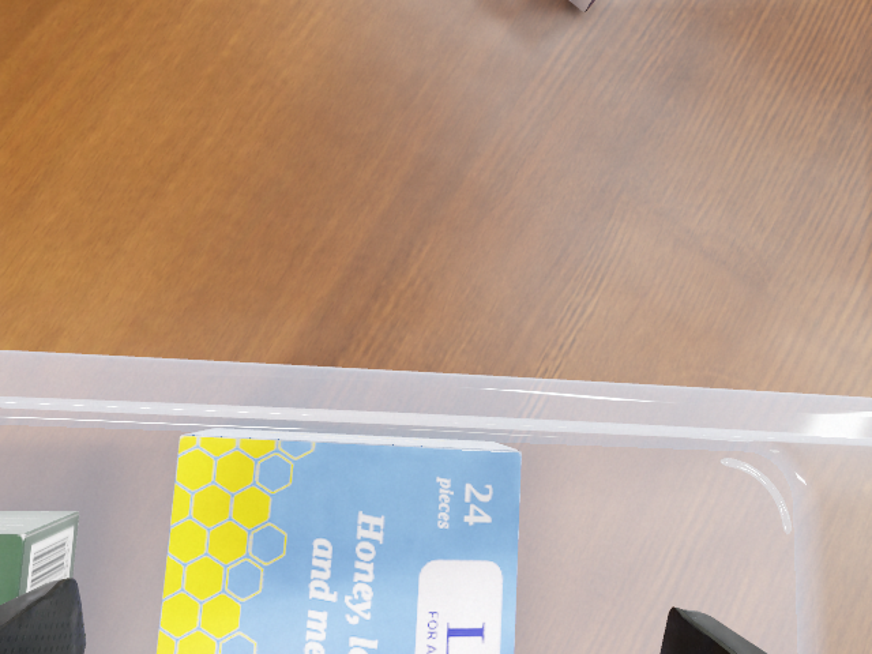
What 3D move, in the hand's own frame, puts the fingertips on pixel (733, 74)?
Right 0.111 meters / up 0.096 meters / forward 0.134 meters

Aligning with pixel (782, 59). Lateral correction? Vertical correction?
Right 0.129 meters / up 0.101 meters

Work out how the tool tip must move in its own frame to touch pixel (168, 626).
Left 0.048 meters / down 0.022 meters / forward 0.024 meters

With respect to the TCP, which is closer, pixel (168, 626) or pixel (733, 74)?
Pixel (168, 626)

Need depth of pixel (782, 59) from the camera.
0.199 meters

